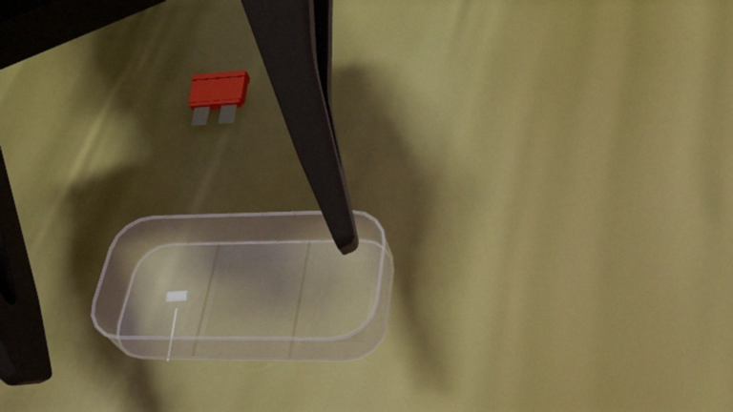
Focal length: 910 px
Q1. Give me the range from the camera to the clear plastic case at (282, 309). Measure in m.
A1. 0.238 m.

Q2. Say how far the clear plastic case at (282, 309) is from the spot at pixel (29, 30). Measure in m.
A2. 0.092 m.

Q3. Calculate the distance from the red blade fuse at (214, 97) to the spot at pixel (52, 33). Measure in m.
A3. 0.084 m.

Q4. Tell me if the spot at pixel (92, 9) is farther away than the red blade fuse at (214, 97). (Y/N)
A4. N.

Q5. Distance from the spot at pixel (221, 109) to the spot at pixel (92, 9) (m)?
A5. 0.085 m.

Q6. I'd like the distance from the camera to the spot at pixel (221, 109). Measure in m.
A6. 0.283 m.

